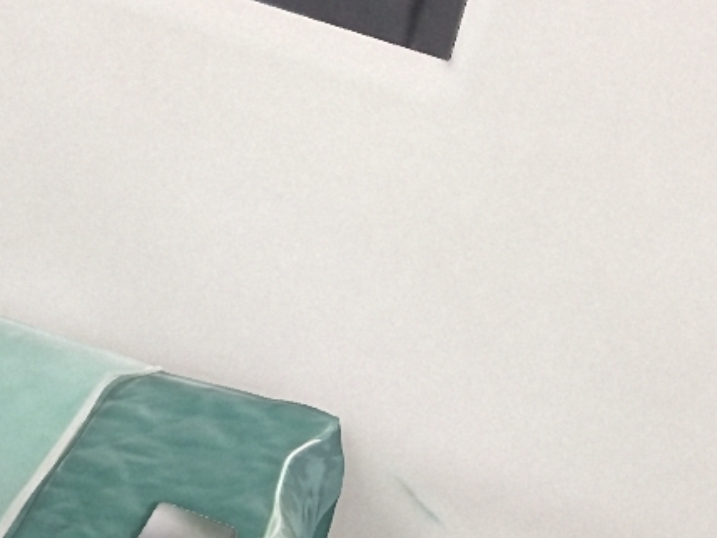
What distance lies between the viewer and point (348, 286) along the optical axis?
89.6cm

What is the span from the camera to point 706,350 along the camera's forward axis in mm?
847

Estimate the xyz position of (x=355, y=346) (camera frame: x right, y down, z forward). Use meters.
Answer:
(-0.003, 0.071, 0.936)

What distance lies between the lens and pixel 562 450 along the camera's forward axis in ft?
3.125

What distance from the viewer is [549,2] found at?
713mm

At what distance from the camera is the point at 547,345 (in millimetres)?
883

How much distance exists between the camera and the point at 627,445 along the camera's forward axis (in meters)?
0.929

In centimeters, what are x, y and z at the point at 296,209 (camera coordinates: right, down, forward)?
(-5.0, -4.6, 86.1)

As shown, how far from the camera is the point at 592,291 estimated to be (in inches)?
33.05

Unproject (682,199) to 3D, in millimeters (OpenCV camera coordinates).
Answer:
(234, -48, 773)

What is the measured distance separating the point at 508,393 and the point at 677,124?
291 millimetres

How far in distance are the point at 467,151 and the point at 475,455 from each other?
0.327 meters

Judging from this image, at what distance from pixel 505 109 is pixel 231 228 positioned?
25.7 cm

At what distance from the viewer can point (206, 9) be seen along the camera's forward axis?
775 mm

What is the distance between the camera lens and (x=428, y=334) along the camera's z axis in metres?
0.907
